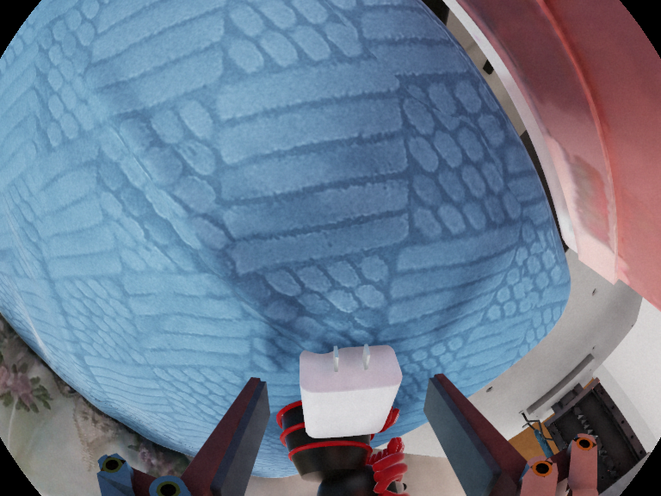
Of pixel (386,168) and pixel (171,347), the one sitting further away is pixel (171,347).
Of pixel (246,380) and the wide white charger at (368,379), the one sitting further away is pixel (246,380).
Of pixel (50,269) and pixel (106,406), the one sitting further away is pixel (106,406).
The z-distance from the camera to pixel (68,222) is 0.073 metres.
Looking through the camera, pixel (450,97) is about 0.075 metres away.
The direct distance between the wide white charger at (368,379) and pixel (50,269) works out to 0.171 metres.
